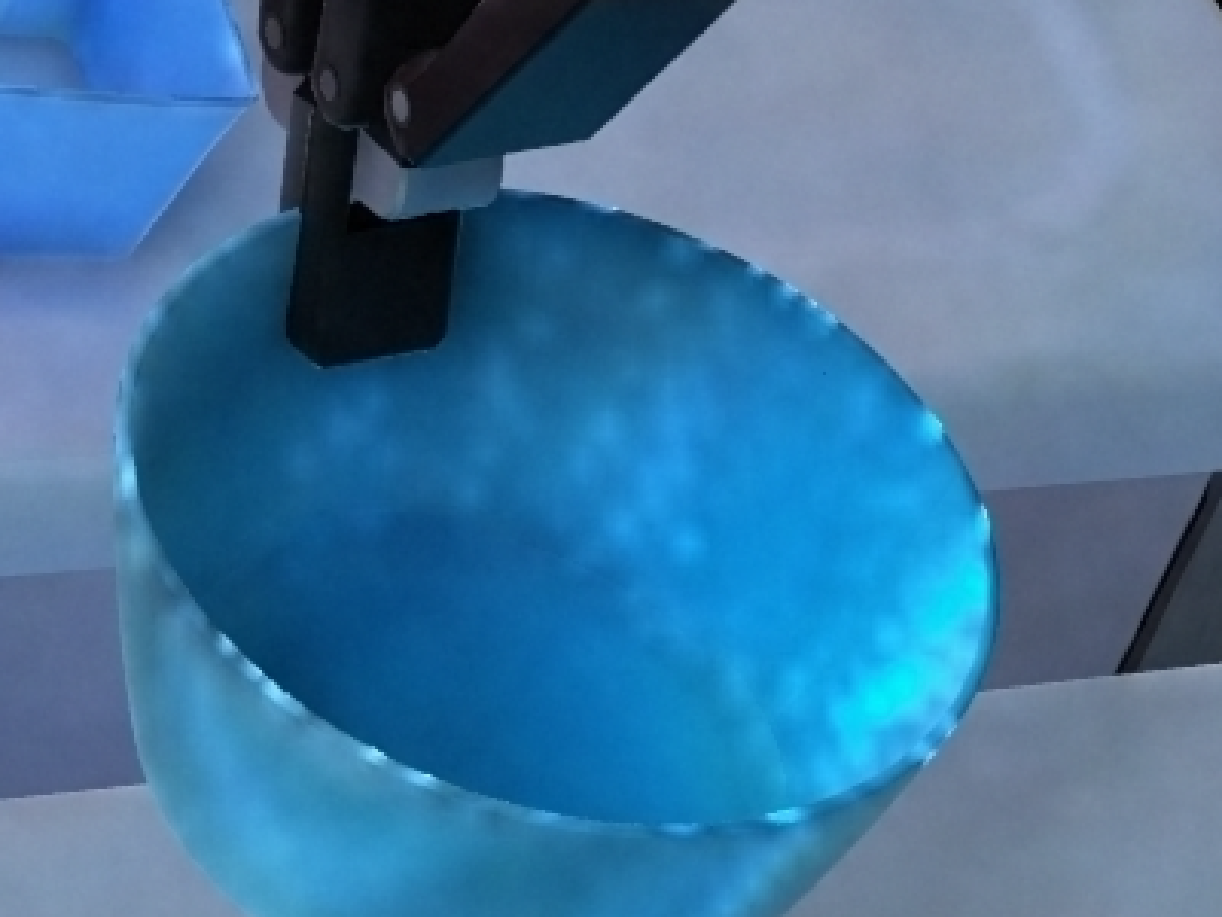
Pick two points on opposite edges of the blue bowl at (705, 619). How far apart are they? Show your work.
True size ~ 11.7 cm
Edge pixels: (122, 640), (996, 563)
Apparent size = sqrt((996 - 122)**2 + (640 - 563)**2) = 877 px
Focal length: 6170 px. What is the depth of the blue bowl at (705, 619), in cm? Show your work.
Distance = focal length * true size / apparent size = 6170 * 11.7 / 877 = 82.3 cm
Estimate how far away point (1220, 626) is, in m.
1.12
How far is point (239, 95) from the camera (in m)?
0.98
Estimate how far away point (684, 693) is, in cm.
85.0
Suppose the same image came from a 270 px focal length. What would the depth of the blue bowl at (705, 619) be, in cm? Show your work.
Distance = focal length * true size / apparent size = 270 * 11.7 / 877 = 3.6 cm
